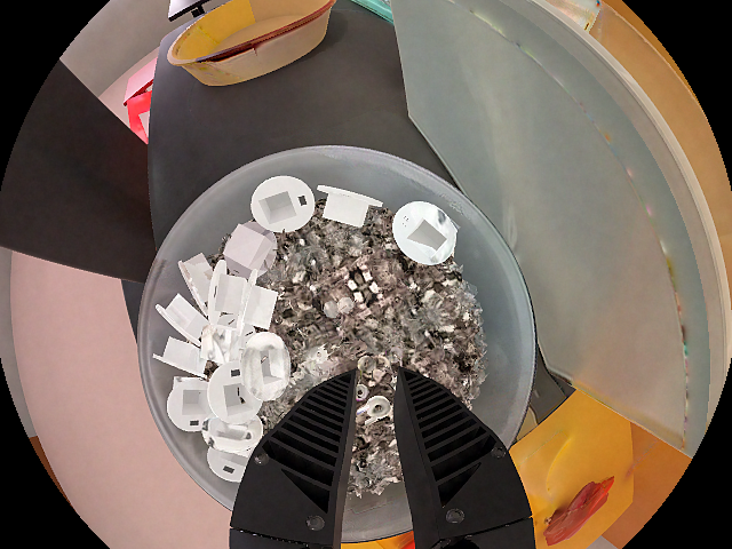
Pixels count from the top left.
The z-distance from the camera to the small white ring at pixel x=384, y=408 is 10 cm.
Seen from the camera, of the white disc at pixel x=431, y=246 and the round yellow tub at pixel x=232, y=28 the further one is the round yellow tub.
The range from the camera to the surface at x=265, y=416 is 13 cm.
